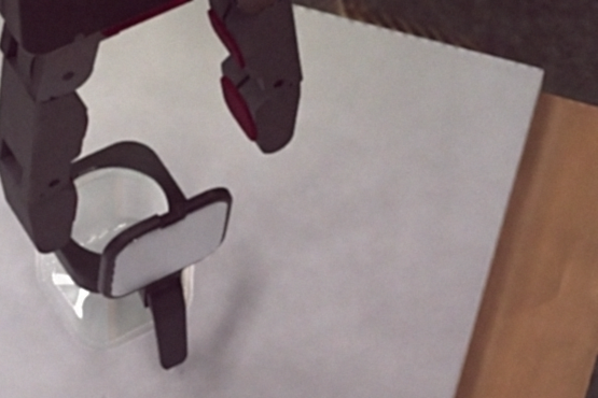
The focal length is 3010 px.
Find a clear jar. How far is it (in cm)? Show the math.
Location: (121, 280)
Edge pixels: (96, 350), (158, 156)
Apparent size = √((158 − 96)² + (350 − 156)²) = 204 px
True size ≈ 11.1 cm
Distance from the camera = focal length × true size ÷ apparent size = 3010 × 11.1 ÷ 204 = 163.8 cm
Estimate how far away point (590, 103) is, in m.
2.497
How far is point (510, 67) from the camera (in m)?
1.728
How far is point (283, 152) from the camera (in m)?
1.695
